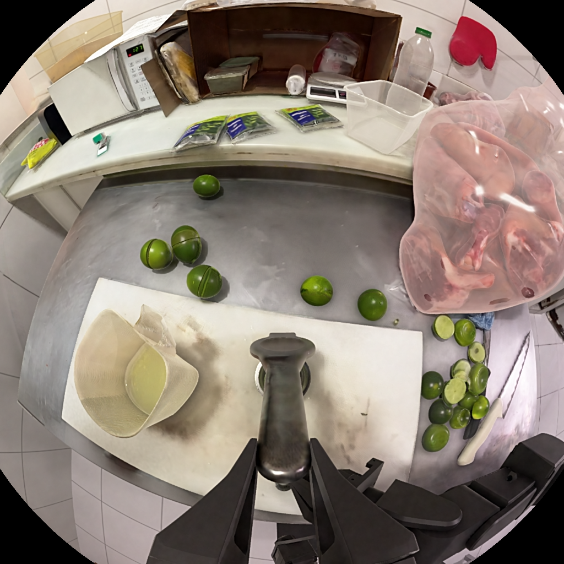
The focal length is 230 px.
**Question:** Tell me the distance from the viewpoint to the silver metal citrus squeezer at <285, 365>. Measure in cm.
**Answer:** About 18.0 centimetres from the camera.

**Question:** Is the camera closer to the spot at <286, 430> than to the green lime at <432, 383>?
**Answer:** yes

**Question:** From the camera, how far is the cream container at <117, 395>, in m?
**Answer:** About 0.235 metres.

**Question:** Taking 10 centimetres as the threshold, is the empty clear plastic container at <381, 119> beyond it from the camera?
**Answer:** yes

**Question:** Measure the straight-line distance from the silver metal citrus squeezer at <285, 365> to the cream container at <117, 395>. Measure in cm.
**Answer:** Roughly 24.8 centimetres.

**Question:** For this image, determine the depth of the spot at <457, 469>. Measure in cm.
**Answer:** Roughly 21.5 centimetres from the viewpoint.

